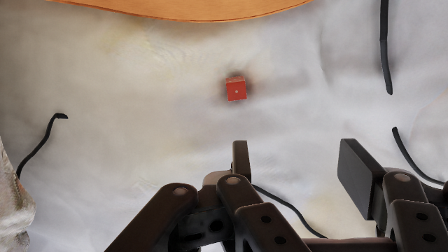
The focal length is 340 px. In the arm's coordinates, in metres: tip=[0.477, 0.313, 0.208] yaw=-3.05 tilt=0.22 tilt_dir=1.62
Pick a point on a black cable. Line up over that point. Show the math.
Black cable: pixel (383, 15)
Going straight down, the gripper lands at: (269, 60)
Offset right in the picture ≈ 0.072 m
Offset up in the picture ≈ 0.042 m
Picture right, in the arm's axes = (cos(yaw), sin(yaw)) = (cos(-3.05), sin(-3.05)) = (-0.996, -0.091)
Picture up, in the arm's axes = (-sin(yaw), cos(yaw)) = (0.091, -0.996)
Move = offset right * picture right + offset up * picture up = 0.072 * (-0.996, -0.091) + 0.042 * (0.091, -0.996) = (-0.068, -0.048) m
New position = tip + move = (0.477, 0.313) + (-0.068, -0.048) = (0.409, 0.265) m
Length of the move = sqrt((-0.068)^2 + (-0.048)^2) = 0.083 m
Already lined up (within 0.02 m)? 0.083 >= 0.02, so no
